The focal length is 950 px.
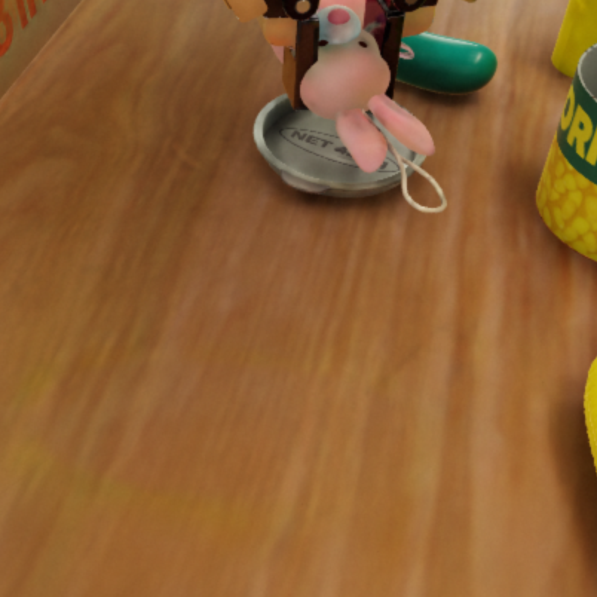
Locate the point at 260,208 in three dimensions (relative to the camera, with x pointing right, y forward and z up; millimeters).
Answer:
(-14, 339, 32)

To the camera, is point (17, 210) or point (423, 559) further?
point (17, 210)

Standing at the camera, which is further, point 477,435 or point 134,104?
point 134,104

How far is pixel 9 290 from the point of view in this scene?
0.30m

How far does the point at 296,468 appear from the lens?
0.862ft

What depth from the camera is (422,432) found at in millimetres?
275

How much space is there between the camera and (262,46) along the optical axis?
16.40 inches

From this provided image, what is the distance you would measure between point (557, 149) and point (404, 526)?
148 mm

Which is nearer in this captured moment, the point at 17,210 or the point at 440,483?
the point at 440,483

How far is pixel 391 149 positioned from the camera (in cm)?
32.7

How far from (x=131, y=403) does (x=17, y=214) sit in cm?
9.3

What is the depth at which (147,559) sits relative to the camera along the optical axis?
0.786 feet

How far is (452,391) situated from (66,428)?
0.11 meters

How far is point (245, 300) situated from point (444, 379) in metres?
0.07

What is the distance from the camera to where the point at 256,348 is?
0.29 meters

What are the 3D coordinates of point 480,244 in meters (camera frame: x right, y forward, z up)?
(0.063, 0.335, 0.019)

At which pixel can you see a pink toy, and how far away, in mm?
(354, 88), 325 mm

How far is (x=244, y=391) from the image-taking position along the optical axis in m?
0.28
